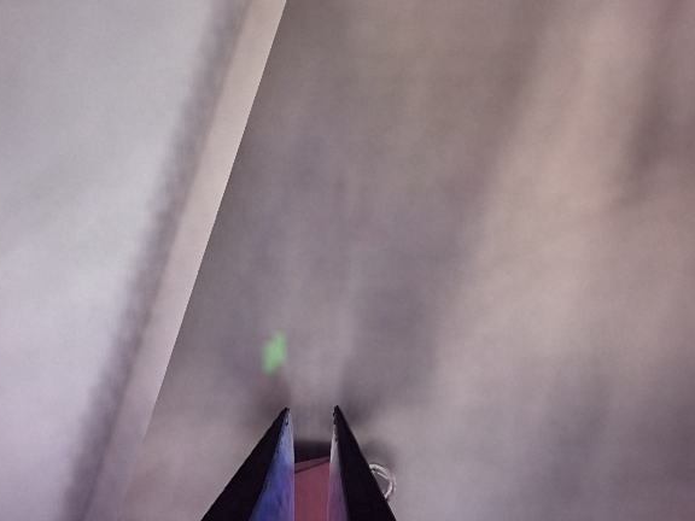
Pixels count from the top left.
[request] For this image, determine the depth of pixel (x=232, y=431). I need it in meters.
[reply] It's about 0.107 m away.
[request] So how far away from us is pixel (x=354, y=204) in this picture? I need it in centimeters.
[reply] Depth: 10.4 cm.
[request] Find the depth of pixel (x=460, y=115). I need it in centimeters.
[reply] Depth: 10.3 cm.
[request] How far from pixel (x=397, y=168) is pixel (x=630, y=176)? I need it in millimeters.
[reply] Just about 56 mm.
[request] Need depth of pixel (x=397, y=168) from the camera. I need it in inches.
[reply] About 4.1 in from the camera.
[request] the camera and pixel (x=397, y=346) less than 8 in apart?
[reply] Yep.
